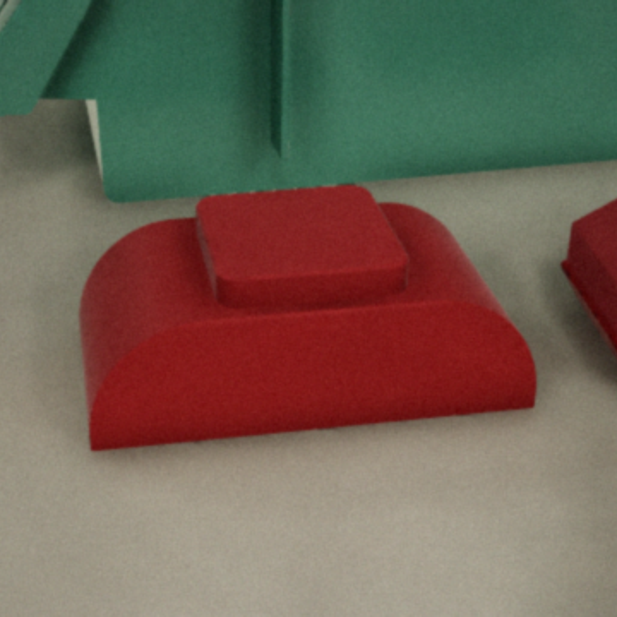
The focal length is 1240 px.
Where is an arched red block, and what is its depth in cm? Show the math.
Pixel: (369, 323)
Endpoints: (80, 330), (491, 290)
Span in the image = sqrt((491 - 80)**2 + (330 - 290)**2) = 413 px
Real span ~ 5.8 cm
Distance from the camera = focal length * real span / span in the image = 1240 * 5.8 / 413 = 17.4 cm
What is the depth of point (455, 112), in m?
0.241
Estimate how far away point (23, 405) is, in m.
0.181
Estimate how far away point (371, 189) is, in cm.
24.3
